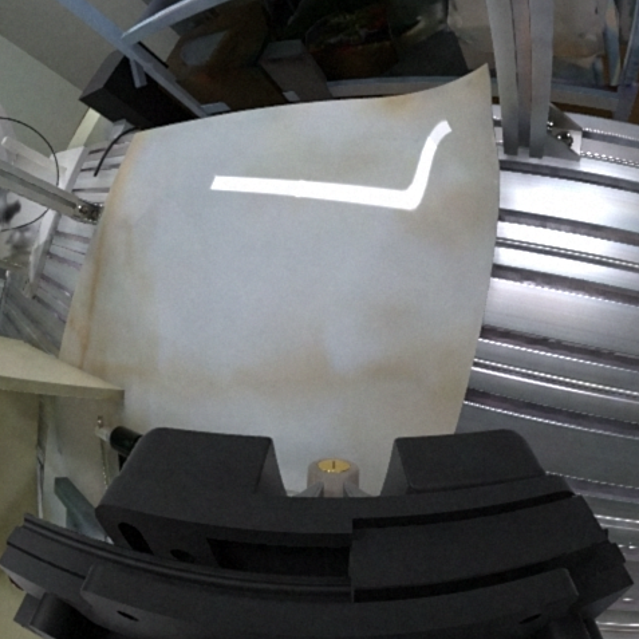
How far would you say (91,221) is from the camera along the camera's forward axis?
443 millimetres

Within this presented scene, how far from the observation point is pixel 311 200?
28.7 cm

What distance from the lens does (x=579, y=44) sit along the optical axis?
0.68m

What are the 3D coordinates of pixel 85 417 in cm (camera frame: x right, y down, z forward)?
(-29.1, 12.7, 38.7)

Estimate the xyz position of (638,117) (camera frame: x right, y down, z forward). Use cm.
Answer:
(100.2, -61.2, 72.0)

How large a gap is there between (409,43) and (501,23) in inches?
48.82

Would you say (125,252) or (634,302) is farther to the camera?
(125,252)

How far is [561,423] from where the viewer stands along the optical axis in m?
0.18

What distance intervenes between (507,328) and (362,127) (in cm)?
19.9

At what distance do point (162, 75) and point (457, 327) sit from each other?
158.7cm

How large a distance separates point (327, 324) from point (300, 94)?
125.5 centimetres

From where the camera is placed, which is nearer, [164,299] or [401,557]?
[401,557]

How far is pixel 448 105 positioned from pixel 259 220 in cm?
18.3

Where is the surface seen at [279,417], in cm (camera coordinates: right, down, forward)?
(-3.0, 7.2, 26.6)

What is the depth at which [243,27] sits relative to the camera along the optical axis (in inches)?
44.84

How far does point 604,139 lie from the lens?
0.20m

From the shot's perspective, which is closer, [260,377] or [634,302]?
[634,302]

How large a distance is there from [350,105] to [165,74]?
1.41 metres

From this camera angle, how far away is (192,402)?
1.008ft

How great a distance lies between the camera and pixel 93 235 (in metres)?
0.45

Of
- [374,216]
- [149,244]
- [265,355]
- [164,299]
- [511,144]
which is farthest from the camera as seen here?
[149,244]

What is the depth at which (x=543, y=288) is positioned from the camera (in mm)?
200

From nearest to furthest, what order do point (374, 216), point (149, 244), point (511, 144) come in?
1. point (511, 144)
2. point (374, 216)
3. point (149, 244)
